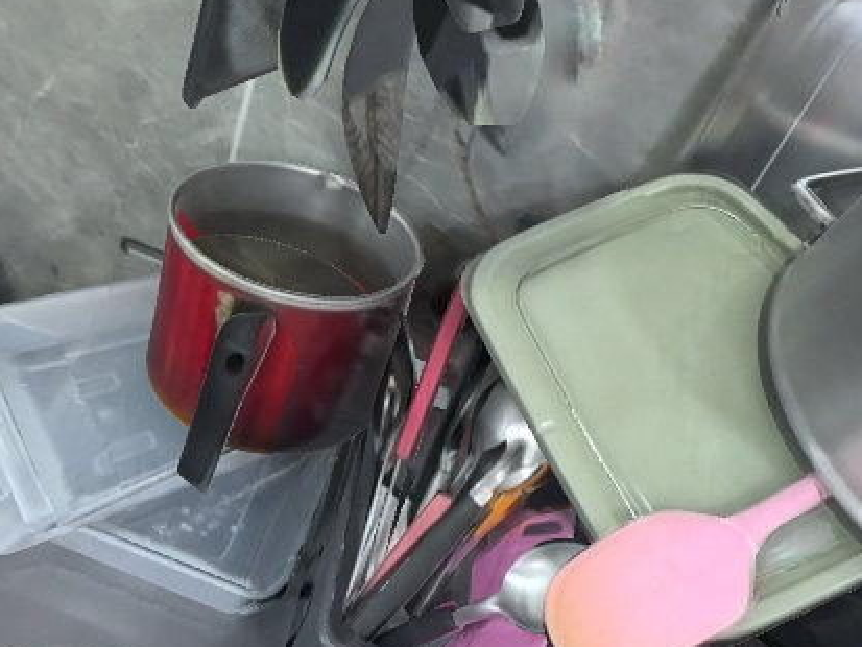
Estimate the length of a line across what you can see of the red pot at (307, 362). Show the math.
Actual size ≈ 16.7 cm
Edge pixels: (264, 454), (304, 164)
Size in pixels = √((304 - 264)² + (454 - 164)²) = 293 px
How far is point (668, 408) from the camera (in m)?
0.376
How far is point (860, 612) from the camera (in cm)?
46.5
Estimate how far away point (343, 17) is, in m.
0.174
